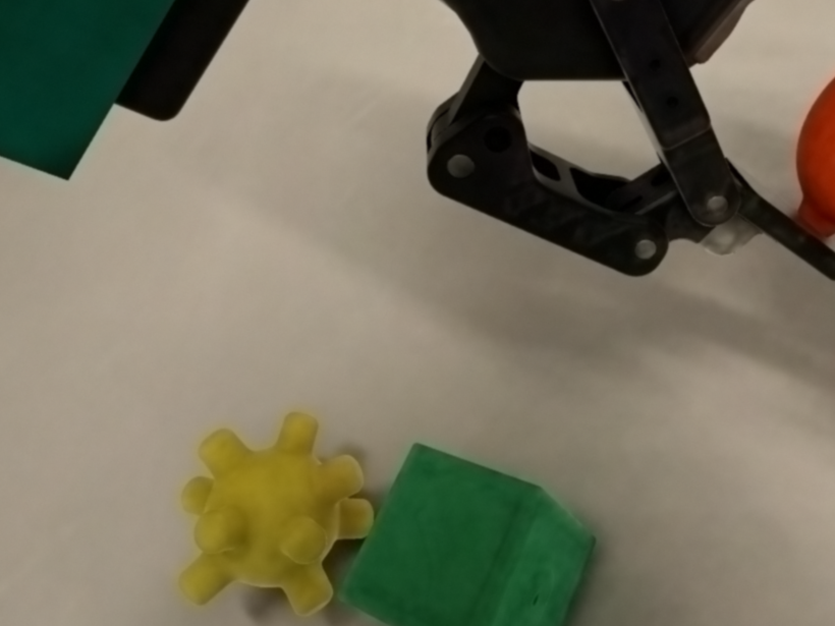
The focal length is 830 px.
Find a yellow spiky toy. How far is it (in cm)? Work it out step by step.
Location: (257, 503)
Edge pixels: (269, 587), (286, 415)
Apparent size = √((286 − 269)² + (587 − 415)²) = 173 px
Actual size ≈ 6.2 cm
Distance = focal length × actual size ÷ apparent size = 830 × 6.2 ÷ 173 = 29.7 cm
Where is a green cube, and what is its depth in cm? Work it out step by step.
Location: (461, 539)
Edge pixels: (377, 513), (570, 610)
Apparent size = √((570 − 377)² + (610 − 513)²) = 216 px
Actual size ≈ 7.4 cm
Distance = focal length × actual size ÷ apparent size = 830 × 7.4 ÷ 216 = 28.4 cm
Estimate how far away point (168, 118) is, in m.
0.088
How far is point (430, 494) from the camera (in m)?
0.275
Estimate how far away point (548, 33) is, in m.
0.168
